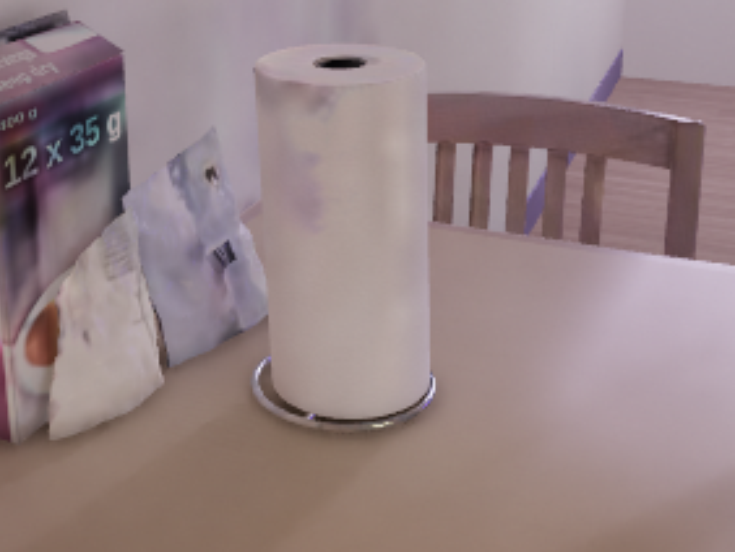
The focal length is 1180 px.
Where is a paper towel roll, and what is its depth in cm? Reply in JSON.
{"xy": [374, 360], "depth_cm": 92.9}
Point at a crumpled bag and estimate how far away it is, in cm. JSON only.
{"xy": [181, 207], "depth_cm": 106.8}
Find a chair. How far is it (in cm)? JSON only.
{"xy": [673, 141], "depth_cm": 138.6}
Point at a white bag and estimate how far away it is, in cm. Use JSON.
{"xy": [84, 391], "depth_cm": 94.7}
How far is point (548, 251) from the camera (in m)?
1.282
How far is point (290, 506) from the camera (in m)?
0.850
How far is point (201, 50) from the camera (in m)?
1.334
